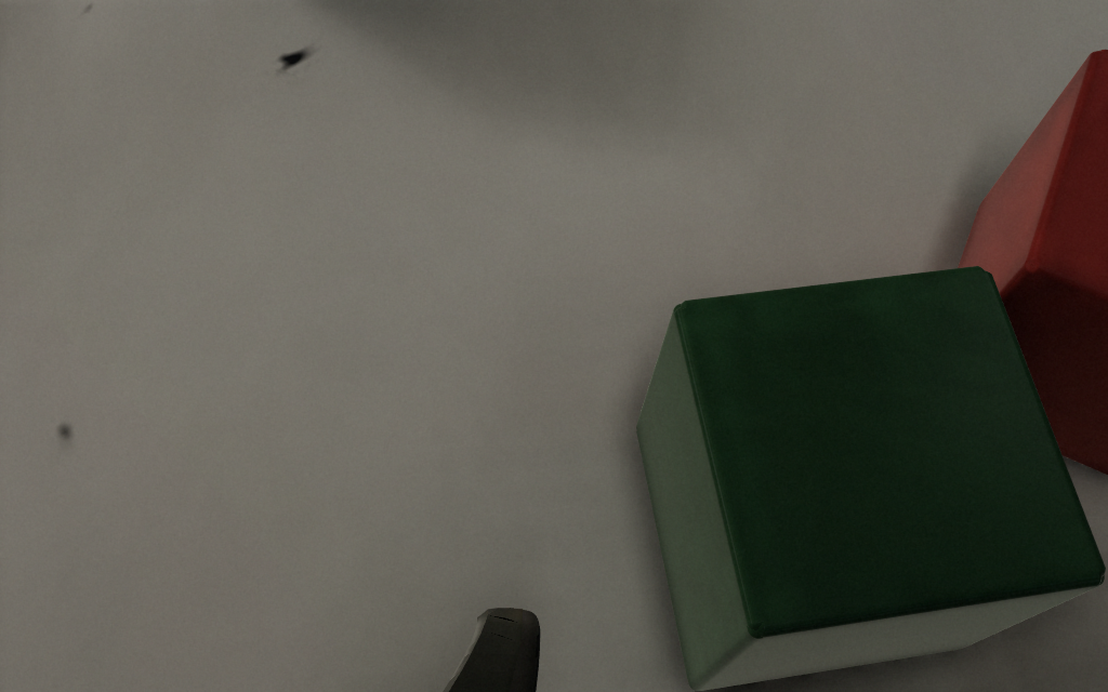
The span of the green cube near (804, 430) from edge to edge is 6 cm.
Relative to the camera, the green cube near (804, 430) sits at a depth of 15 cm.
